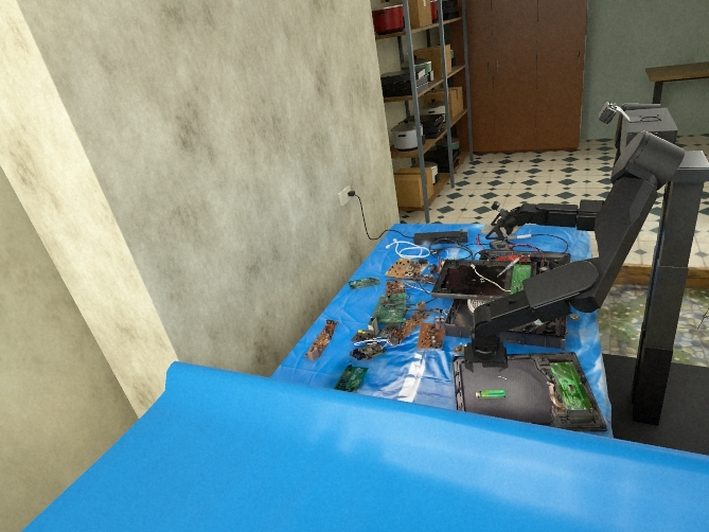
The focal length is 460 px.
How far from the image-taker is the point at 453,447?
101.2cm

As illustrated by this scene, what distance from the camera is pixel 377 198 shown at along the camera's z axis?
285.1 centimetres

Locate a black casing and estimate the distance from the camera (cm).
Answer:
[458, 285], 178.2 cm

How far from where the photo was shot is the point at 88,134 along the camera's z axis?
1.201 m

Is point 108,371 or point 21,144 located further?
point 108,371

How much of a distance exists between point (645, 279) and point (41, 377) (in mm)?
3106

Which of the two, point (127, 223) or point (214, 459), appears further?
point (127, 223)

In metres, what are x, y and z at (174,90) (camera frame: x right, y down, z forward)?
(-0.560, -0.546, 1.431)

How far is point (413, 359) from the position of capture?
1.561 metres

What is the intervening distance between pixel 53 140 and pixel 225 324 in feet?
2.607

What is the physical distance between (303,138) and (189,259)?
0.845 metres

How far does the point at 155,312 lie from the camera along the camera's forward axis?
4.696ft

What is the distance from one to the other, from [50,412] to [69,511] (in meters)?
0.581

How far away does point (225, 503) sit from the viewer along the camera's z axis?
106.3 centimetres

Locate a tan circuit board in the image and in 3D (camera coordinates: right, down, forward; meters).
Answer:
(399, 265), at (0.211, -0.003, 2.153)

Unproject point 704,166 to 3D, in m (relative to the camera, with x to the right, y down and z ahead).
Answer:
(0.929, -0.263, 1.188)

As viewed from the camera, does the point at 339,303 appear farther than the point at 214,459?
Yes

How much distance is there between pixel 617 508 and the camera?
0.851 meters

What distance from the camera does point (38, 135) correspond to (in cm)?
124.0
